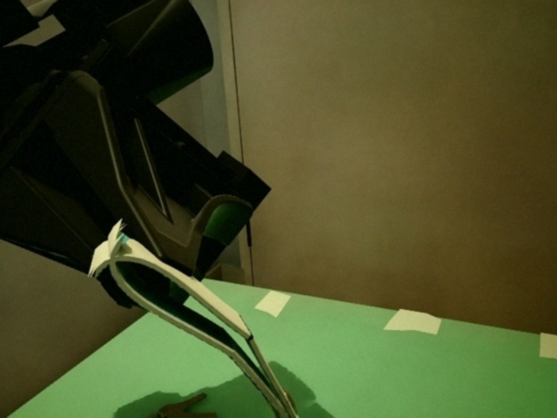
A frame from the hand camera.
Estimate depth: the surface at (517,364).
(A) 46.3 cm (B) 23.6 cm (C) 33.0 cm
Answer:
A
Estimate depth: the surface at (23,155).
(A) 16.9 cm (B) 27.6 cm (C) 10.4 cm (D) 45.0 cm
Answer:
A
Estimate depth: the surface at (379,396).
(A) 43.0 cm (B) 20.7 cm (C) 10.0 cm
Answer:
A
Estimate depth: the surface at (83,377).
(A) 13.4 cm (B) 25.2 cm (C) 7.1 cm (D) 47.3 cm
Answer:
D
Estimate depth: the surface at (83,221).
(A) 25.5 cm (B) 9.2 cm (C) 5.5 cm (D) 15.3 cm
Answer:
D
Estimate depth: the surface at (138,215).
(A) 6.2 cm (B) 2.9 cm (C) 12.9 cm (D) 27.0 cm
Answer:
C
